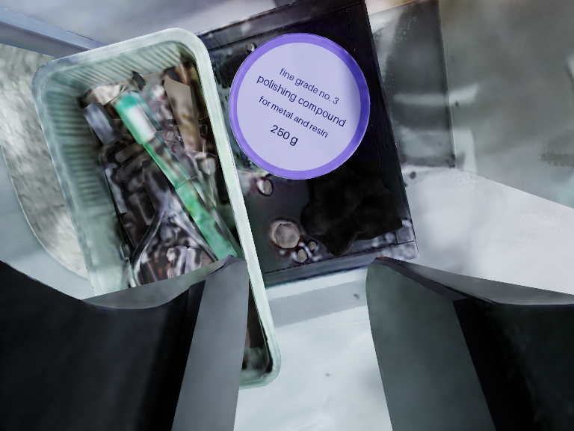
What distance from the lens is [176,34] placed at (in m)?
0.294

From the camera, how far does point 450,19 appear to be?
63.9 cm

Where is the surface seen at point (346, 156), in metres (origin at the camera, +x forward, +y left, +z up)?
(0.288, -0.040, 0.040)

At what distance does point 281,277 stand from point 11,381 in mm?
366

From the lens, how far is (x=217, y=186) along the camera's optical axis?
1.148ft

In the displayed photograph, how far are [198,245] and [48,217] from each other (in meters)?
0.615

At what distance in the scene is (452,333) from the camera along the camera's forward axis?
0.056 meters

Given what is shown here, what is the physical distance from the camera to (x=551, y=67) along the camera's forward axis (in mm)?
378

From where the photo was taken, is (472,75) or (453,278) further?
(472,75)

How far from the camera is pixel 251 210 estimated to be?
37.7 cm

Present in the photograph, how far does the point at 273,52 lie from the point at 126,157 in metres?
0.157

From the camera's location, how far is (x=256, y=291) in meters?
0.327

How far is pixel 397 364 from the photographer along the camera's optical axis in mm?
85

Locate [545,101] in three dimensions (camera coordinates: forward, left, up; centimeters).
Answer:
(39.7, -24.1, 10.6)

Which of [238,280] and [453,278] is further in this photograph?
[238,280]

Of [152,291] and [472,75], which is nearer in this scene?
[152,291]

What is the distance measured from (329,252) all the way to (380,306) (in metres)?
0.279
